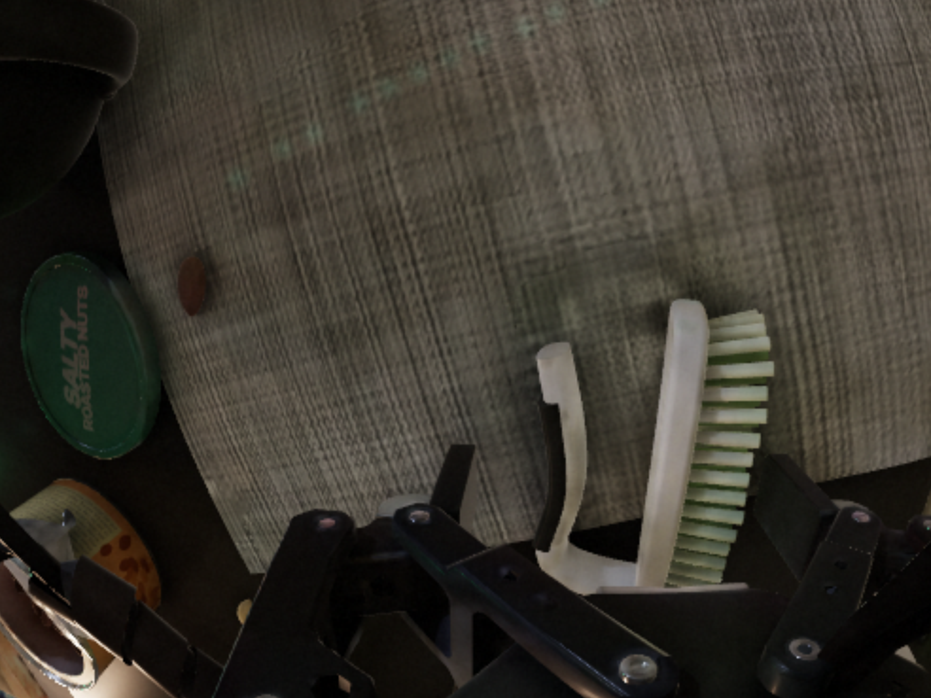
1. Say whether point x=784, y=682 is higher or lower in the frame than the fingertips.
lower
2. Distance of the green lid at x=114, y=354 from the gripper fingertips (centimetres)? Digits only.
18.9
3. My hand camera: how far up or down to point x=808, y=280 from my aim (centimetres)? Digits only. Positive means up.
+5.6
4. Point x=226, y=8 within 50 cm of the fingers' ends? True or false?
true
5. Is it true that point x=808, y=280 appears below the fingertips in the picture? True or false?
false
